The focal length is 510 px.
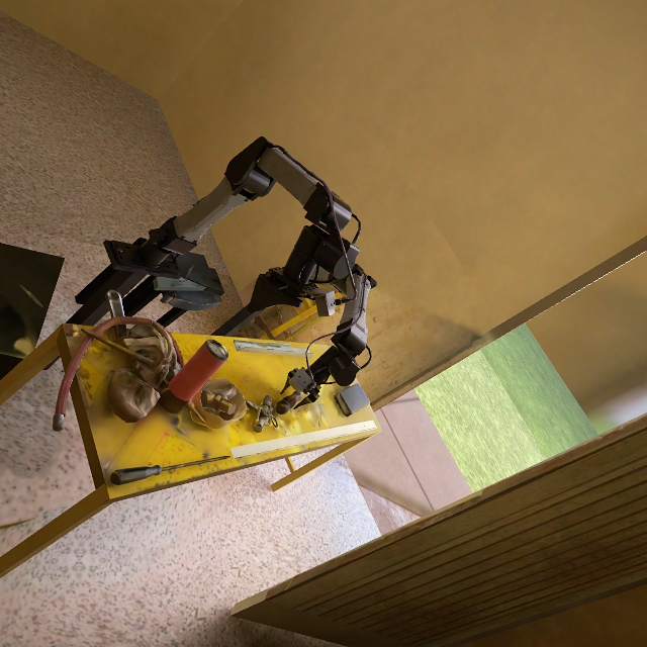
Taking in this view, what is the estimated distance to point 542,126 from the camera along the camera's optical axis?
1939 millimetres

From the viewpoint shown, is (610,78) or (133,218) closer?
(610,78)

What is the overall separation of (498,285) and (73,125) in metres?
2.044

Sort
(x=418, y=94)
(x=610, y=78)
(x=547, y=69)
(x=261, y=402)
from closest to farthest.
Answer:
(x=261, y=402) < (x=610, y=78) < (x=547, y=69) < (x=418, y=94)

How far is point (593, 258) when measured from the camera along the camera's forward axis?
5.932ft

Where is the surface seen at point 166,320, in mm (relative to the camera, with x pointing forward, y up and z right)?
(1804, 9, -559)

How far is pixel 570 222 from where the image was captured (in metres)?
1.858

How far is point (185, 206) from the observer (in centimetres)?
275.4

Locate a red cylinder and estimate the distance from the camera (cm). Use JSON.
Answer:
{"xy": [192, 375], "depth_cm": 104.5}

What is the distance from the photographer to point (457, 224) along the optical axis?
208.1 cm

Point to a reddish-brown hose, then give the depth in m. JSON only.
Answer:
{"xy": [69, 373], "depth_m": 0.933}

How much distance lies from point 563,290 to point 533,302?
0.112 meters

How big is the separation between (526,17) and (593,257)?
1.007 meters

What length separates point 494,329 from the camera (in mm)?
1957

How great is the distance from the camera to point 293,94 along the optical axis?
2.618 metres

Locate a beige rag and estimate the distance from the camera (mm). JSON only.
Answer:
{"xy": [122, 391], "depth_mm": 966}

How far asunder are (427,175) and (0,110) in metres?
1.760

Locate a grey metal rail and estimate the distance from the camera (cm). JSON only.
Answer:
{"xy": [284, 348], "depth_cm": 161.7}

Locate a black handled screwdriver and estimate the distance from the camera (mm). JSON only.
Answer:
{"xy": [143, 471], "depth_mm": 928}

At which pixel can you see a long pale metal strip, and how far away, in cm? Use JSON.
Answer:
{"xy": [289, 440], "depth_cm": 136.6}

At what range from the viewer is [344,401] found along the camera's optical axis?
1.668m

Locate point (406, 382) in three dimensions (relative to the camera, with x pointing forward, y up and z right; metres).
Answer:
(2.127, -0.248, 0.350)

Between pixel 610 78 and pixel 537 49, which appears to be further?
pixel 537 49
